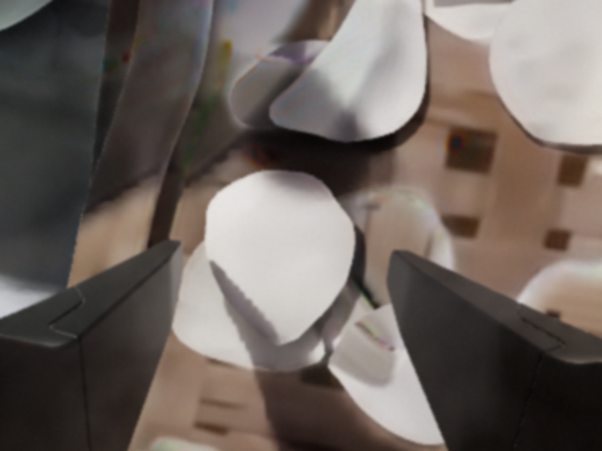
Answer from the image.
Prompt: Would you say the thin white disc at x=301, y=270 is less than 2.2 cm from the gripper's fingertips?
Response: yes

